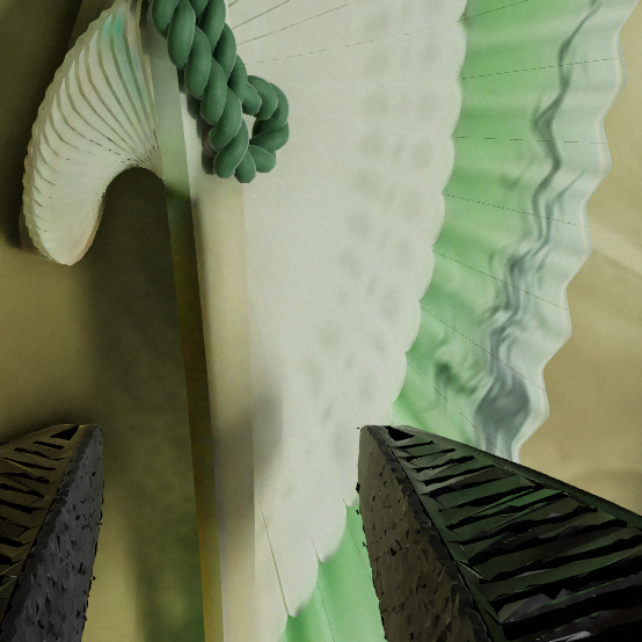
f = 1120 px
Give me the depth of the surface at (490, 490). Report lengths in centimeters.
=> 11.5 centimeters, roughly.
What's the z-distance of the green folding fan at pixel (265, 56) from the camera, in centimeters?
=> Estimated at 13.5 centimeters.
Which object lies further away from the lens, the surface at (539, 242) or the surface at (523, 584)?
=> I think the surface at (539, 242).
